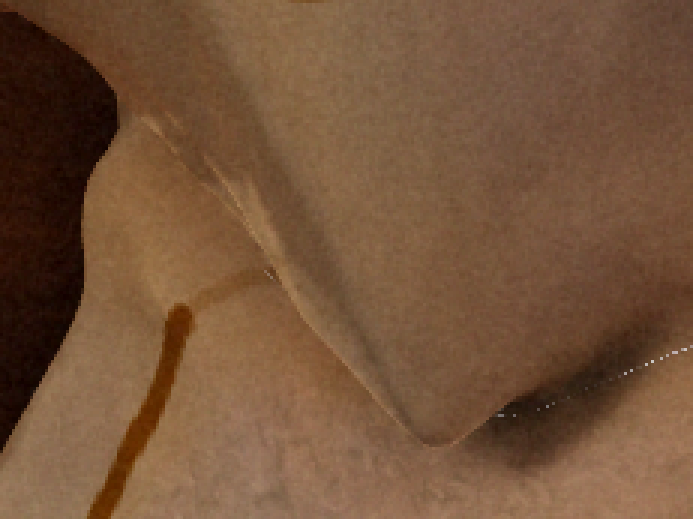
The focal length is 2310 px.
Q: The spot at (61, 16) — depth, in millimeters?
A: 175 millimeters
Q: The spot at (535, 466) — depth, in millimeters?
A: 180 millimeters
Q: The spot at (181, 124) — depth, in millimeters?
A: 173 millimeters
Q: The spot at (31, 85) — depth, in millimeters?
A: 222 millimeters
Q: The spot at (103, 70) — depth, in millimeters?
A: 183 millimeters
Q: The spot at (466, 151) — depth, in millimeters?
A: 160 millimeters
